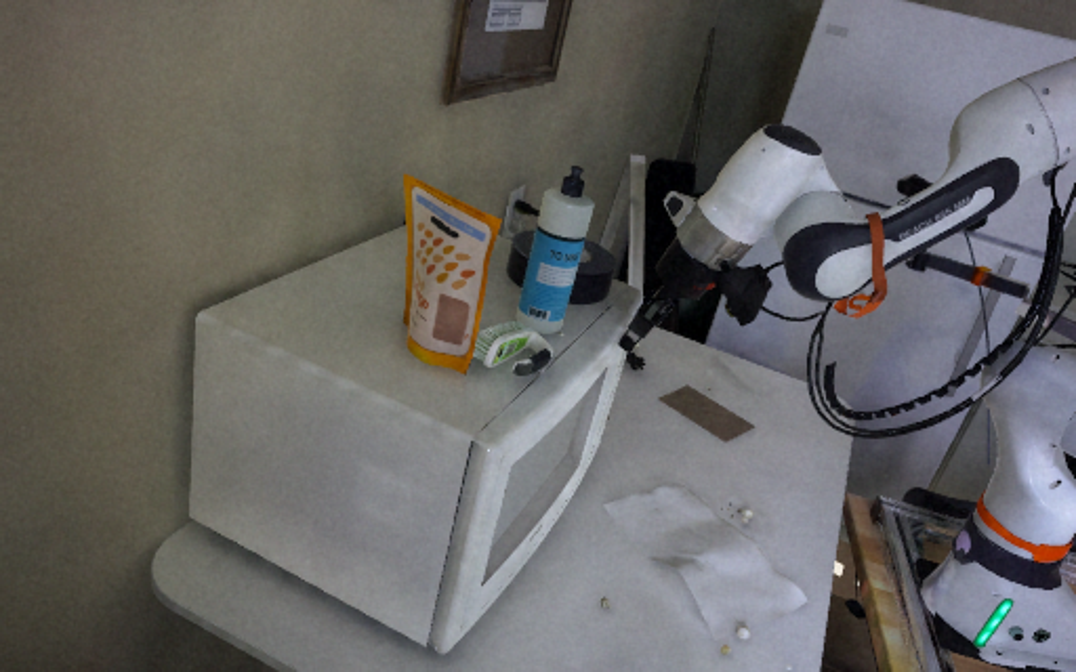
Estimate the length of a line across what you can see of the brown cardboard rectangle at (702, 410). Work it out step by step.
Actual size ≈ 15.6 cm
Opposite edges: (672, 392), (740, 434)
Size in the image = √((740 − 672)² + (434 − 392)²) = 80 px
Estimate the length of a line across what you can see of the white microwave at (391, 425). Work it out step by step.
Actual size ≈ 53.1 cm
Opposite edges: (193, 366), (579, 481)
Size in the image = √((579 − 193)² + (481 − 366)²) = 403 px
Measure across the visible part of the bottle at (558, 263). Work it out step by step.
Actual size ≈ 6.1 cm
Opposite edges: (529, 256), (577, 268)
Size in the image = √((577 − 529)² + (268 − 256)²) = 49 px
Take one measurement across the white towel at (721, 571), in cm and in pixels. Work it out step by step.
Actual size ≈ 26.5 cm
Opposite edges: (653, 491), (764, 621)
Size in the image = √((764 − 653)² + (621 − 491)²) = 171 px
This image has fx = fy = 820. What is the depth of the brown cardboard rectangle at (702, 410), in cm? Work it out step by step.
Distance from the camera = focal length × actual size ÷ size in the image = 820 × 15.6 ÷ 80 = 159.9 cm
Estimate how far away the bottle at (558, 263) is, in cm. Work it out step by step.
Distance from the camera = focal length × actual size ÷ size in the image = 820 × 6.1 ÷ 49 = 102.1 cm
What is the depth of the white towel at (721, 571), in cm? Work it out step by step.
Distance from the camera = focal length × actual size ÷ size in the image = 820 × 26.5 ÷ 171 = 127.1 cm
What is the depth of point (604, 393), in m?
1.19
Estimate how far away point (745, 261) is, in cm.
236.3
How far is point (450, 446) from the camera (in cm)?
82.0
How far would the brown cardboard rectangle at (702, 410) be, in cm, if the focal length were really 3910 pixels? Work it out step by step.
Distance from the camera = focal length × actual size ÷ size in the image = 3910 × 15.6 ÷ 80 = 762.5 cm
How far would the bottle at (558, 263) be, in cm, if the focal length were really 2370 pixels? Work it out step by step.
Distance from the camera = focal length × actual size ÷ size in the image = 2370 × 6.1 ÷ 49 = 295.0 cm
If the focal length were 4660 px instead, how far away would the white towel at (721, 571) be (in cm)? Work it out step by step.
Distance from the camera = focal length × actual size ÷ size in the image = 4660 × 26.5 ÷ 171 = 722.2 cm
